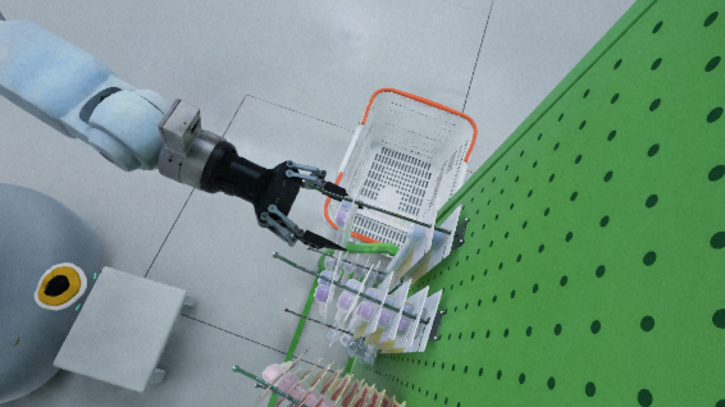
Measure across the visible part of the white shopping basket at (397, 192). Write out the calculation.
Real span ≈ 34.9 cm
Edges: (353, 135), (466, 174)
Span in the image = √((466 - 353)² + (174 - 135)²) = 120 px
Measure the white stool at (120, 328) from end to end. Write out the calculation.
Real span ≈ 23.0 cm
Edges: (80, 311), (164, 347)
Span in the image = √((164 - 80)² + (347 - 311)²) = 91 px
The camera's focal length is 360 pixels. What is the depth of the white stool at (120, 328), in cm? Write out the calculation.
Distance = focal length · real span / span in the image = 360 · 23.0 / 91 = 91.0 cm
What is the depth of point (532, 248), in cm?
22.6
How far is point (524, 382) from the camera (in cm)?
18.6
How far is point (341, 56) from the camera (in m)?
1.459
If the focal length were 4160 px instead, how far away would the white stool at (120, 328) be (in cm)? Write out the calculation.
Distance = focal length · real span / span in the image = 4160 · 23.0 / 91 = 1051.4 cm
